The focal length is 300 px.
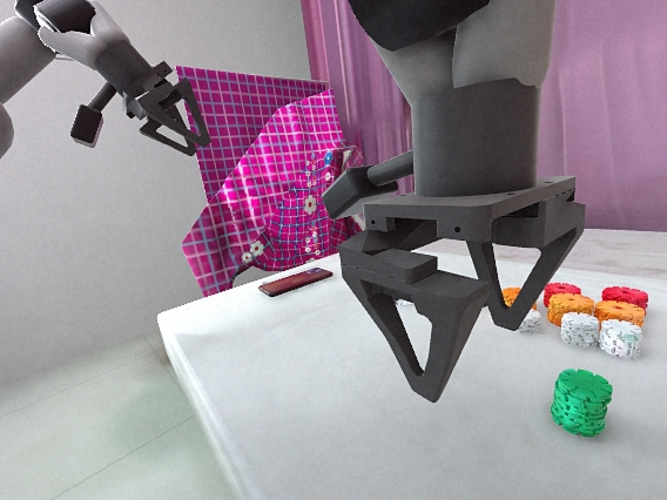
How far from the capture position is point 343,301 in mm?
570

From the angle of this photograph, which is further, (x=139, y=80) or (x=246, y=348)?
(x=246, y=348)

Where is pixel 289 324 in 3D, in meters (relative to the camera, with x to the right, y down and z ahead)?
(-0.074, 0.125, 0.506)

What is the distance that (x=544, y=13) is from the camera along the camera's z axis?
108 mm

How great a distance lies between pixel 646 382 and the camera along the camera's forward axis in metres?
0.29

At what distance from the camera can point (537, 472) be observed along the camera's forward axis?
223 mm

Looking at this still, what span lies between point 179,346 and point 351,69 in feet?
4.08

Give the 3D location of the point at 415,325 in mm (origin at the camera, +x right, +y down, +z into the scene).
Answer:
(121, 112, 448)

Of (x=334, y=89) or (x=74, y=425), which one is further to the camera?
(x=334, y=89)

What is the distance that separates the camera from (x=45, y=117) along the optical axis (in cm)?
132.9

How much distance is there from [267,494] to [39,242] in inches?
67.77

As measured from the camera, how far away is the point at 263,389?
0.35m

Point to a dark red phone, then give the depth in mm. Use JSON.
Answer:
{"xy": [312, 274], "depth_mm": 722}

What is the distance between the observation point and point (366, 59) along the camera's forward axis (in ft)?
3.90

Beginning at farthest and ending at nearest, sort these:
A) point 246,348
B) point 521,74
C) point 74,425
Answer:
point 74,425
point 246,348
point 521,74

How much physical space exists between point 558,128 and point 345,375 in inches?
33.97

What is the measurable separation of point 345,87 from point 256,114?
415 millimetres

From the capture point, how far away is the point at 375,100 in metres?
1.21
